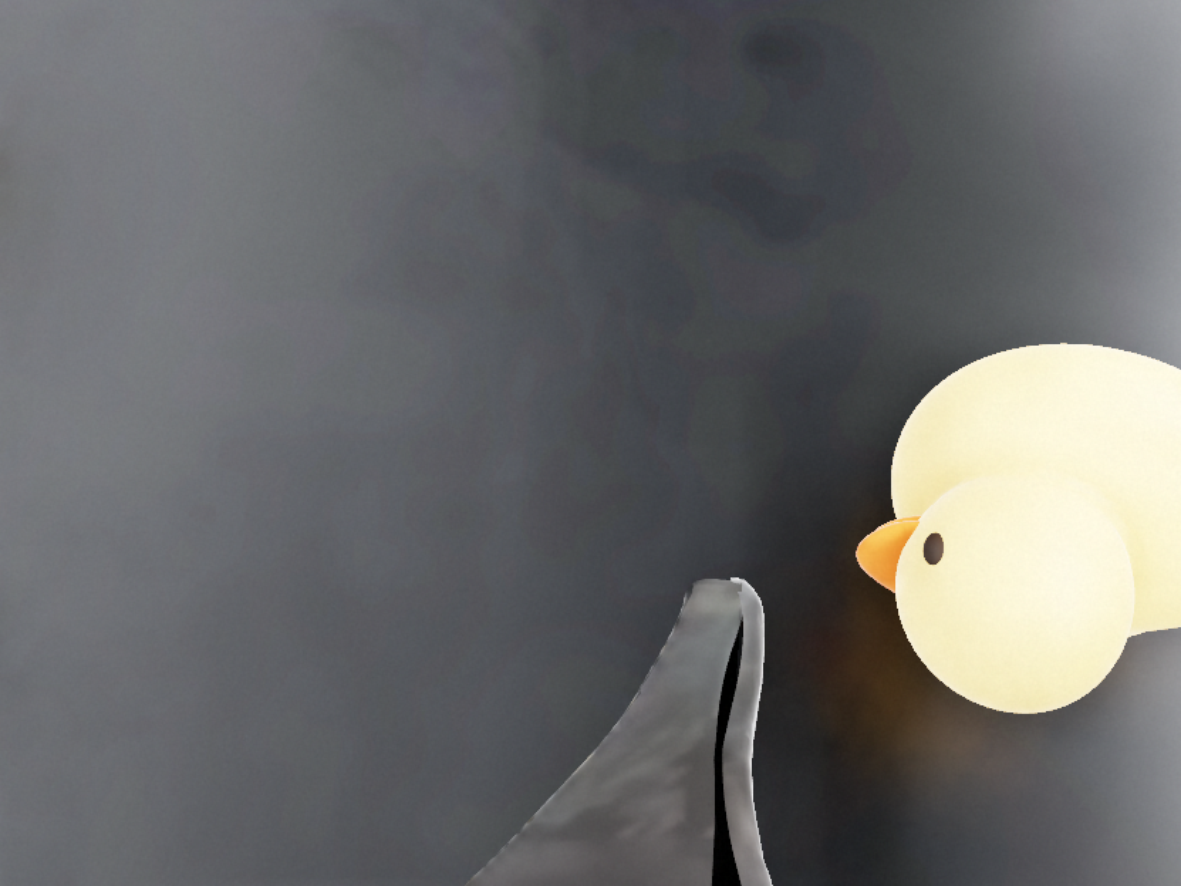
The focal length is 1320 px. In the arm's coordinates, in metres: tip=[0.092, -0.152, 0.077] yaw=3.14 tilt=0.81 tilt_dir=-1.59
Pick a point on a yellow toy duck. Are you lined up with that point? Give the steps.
Yellow toy duck: at (1014, 502)
Going straight down, the gripper lands at: (1007, 783)
Gap right in the picture ≈ -0.007 m
Gap up in the picture ≈ 0.026 m
Picture right, in the arm's axes = (cos(yaw), sin(yaw)) = (cos(3.14), sin(3.14)) = (-1.000, 0.002)
Picture up, in the arm's axes = (-sin(yaw), cos(yaw)) = (-0.002, -1.000)
Move = gap right × picture right + gap up × picture up = -0.007 × (-1.000, 0.002) + 0.026 × (-0.002, -1.000) = (0.007, -0.026) m
Target = tip + move = (0.092, -0.152) + (0.007, -0.026) = (0.099, -0.178) m
Length of the move = √(0.007² + (-0.026)²) = 0.027 m
Lined up (within 0.02 m)? 0.027 ≥ 0.02, so no
